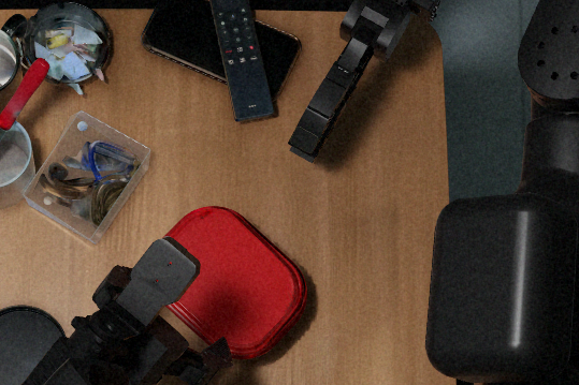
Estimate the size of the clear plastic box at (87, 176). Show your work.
Real size ≈ 11.8 cm
Endpoints: (59, 222), (117, 129)
Size in pixels = √((117 - 59)² + (222 - 129)²) = 110 px
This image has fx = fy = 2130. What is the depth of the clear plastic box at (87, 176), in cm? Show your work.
Distance = focal length · real size / size in pixels = 2130 · 11.8 / 110 = 228.5 cm
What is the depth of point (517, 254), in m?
1.704
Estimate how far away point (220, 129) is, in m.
2.315
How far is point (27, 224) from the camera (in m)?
2.248
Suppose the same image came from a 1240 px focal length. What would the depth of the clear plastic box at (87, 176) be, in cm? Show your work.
Distance = focal length · real size / size in pixels = 1240 · 11.8 / 110 = 133.0 cm
